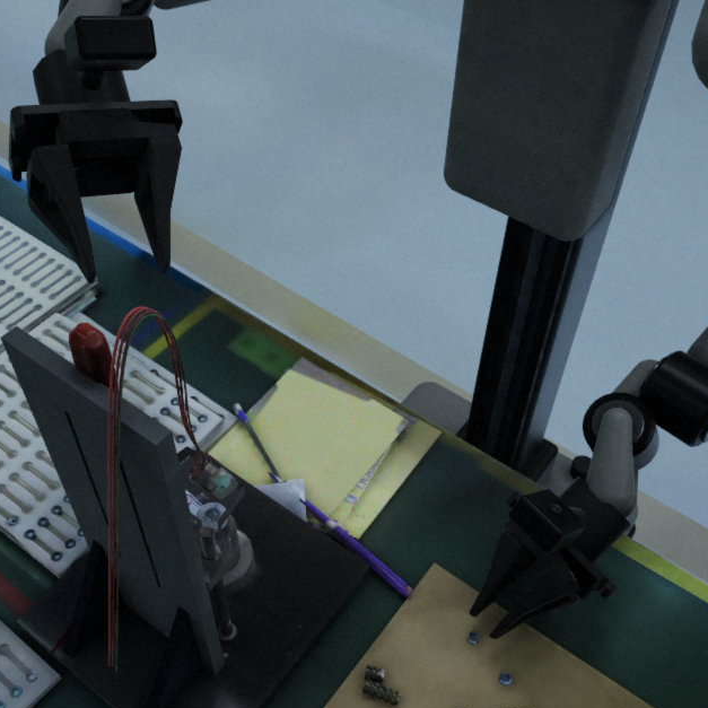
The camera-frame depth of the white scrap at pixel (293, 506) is 0.807 m.
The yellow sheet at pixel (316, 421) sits 0.872 m from the camera.
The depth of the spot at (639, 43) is 0.727 m.
